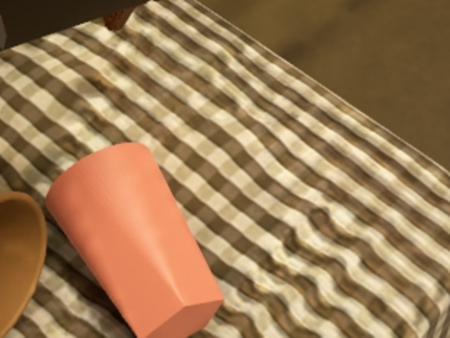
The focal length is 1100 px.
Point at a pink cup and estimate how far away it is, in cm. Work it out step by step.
Pixel: (111, 196)
Endpoints: (90, 269), (185, 221)
Apparent span = sqrt((185 - 90)^2 + (269 - 221)^2) = 106 px
Actual span ≈ 5.6 cm
Distance from the camera = focal length * actual span / apparent span = 1100 * 5.6 / 106 = 58.1 cm
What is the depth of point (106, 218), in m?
0.577
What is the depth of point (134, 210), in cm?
57.8
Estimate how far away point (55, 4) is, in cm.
36.7
